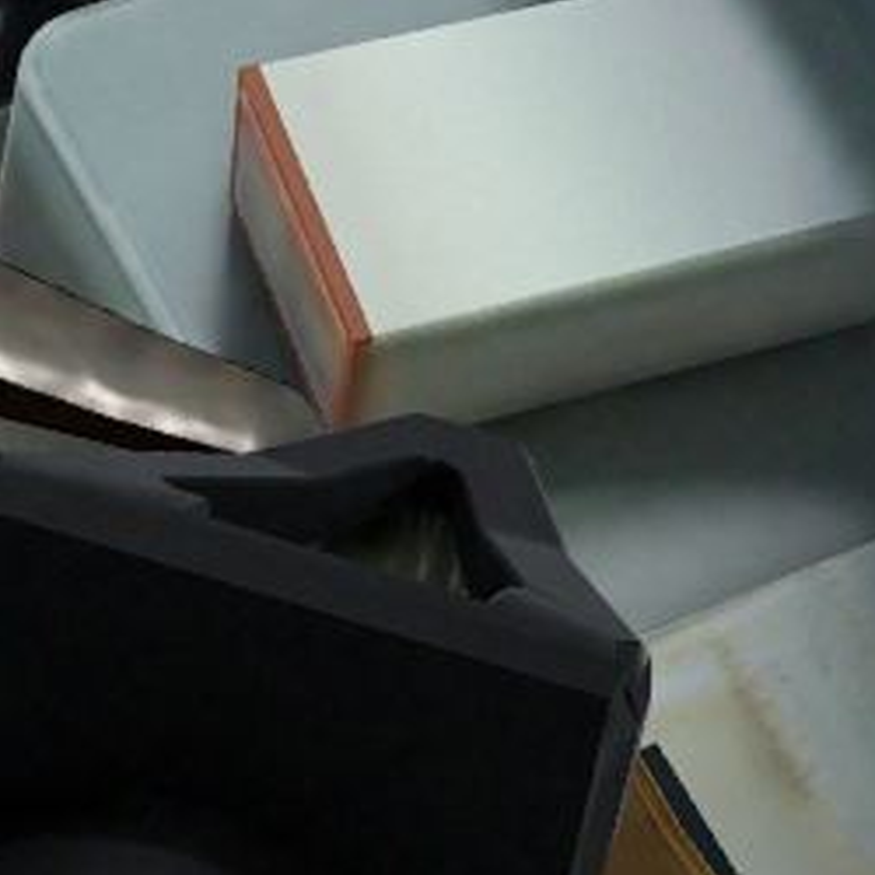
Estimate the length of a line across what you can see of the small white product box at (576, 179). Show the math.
Physical size ≈ 9.3 cm
Opposite edges: (540, 4), (620, 384)
Size in pixels = √((620 − 540)² + (384 − 4)²) = 388 px
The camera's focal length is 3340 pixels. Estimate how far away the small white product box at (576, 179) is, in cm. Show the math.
Depth = focal length × physical size / size in pixels = 3340 × 9.3 / 388 = 80.1 cm
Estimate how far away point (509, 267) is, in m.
0.769
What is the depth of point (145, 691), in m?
0.280
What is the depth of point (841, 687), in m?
0.794
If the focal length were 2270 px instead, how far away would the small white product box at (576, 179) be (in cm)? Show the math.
Depth = focal length × physical size / size in pixels = 2270 × 9.3 / 388 = 54.4 cm
